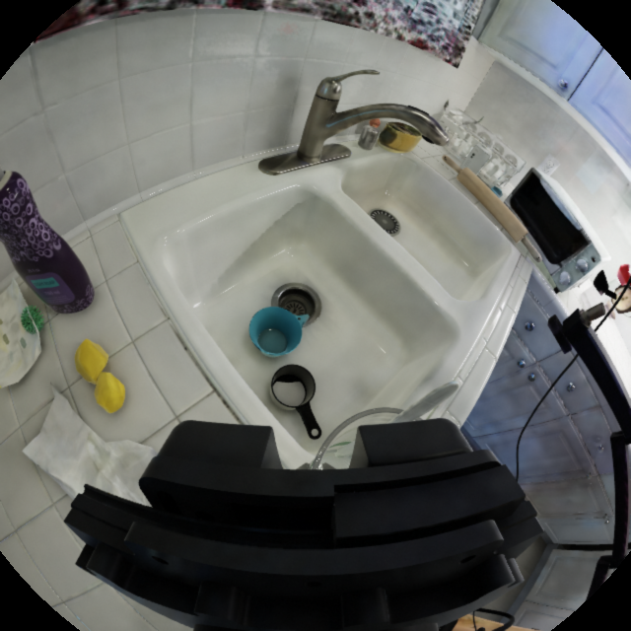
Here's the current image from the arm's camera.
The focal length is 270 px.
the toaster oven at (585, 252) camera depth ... 18.6 in
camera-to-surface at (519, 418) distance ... 35.2 in
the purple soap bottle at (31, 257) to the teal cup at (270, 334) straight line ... 17.3 in
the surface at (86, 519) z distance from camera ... 1.0 in
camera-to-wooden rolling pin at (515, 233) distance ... 24.2 in
